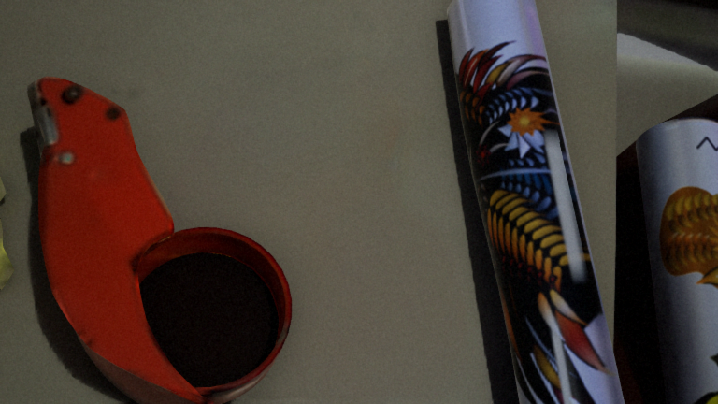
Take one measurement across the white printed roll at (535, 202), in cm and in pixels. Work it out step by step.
True size ≈ 5.0 cm
Edges: (481, 214), (577, 193)
Apparent size = sqrt((577 - 481)^2 + (214 - 193)^2) = 98 px
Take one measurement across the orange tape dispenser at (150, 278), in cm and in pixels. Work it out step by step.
True size ≈ 13.3 cm
Edges: (39, 169), (257, 383)
Apparent size = sqrt((257 - 39)^2 + (383 - 169)^2) = 305 px
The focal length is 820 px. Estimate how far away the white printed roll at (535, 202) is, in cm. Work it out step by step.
Depth = focal length * true size / apparent size = 820 * 5.0 / 98 = 41.8 cm
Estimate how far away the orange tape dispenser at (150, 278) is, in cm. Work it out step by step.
Depth = focal length * true size / apparent size = 820 * 13.3 / 305 = 35.8 cm
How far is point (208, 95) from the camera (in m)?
0.446
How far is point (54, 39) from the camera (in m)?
0.444
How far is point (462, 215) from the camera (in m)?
0.444
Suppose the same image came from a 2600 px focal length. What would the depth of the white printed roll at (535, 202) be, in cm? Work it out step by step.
Depth = focal length * true size / apparent size = 2600 * 5.0 / 98 = 132.7 cm
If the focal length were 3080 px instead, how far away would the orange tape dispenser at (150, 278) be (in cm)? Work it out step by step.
Depth = focal length * true size / apparent size = 3080 * 13.3 / 305 = 134.3 cm
